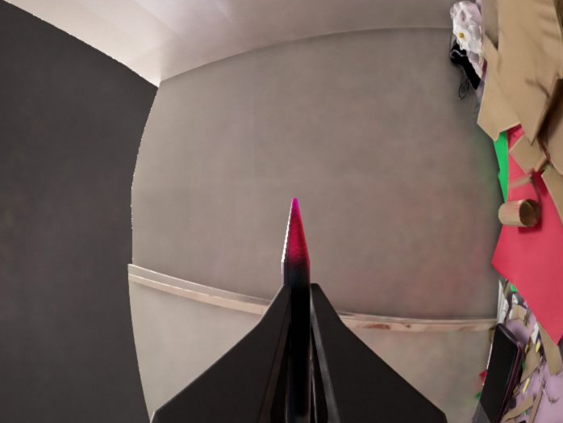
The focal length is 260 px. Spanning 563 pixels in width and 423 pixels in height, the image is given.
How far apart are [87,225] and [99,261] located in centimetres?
26.2

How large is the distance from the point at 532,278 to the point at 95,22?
40.79 inches

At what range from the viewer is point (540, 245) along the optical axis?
20.8 cm

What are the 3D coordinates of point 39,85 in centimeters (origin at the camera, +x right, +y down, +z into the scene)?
(-153.8, -78.3, 102.5)

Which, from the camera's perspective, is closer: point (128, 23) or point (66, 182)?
point (128, 23)

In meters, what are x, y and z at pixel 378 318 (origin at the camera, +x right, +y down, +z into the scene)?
(0.165, 0.183, 0.404)

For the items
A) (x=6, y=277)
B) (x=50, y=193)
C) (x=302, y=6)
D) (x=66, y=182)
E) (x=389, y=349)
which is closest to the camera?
(x=389, y=349)

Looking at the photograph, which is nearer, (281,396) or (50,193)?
(281,396)

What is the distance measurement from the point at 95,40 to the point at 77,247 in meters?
1.36

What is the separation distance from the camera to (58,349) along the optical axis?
109.4 centimetres

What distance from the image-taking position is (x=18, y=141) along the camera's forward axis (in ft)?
3.15

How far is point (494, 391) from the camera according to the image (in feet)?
0.80

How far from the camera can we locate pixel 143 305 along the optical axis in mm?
634

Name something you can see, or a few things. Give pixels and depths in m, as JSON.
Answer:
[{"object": "cardboard strip", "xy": [552, 349], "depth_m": 0.147}, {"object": "black phone", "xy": [495, 387], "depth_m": 0.243}, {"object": "tapered cardboard scrap", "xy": [535, 359], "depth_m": 0.177}]

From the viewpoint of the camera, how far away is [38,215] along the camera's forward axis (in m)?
1.11

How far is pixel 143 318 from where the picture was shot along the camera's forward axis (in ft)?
2.08

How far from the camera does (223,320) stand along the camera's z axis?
52.6 cm

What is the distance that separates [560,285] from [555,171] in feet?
0.40
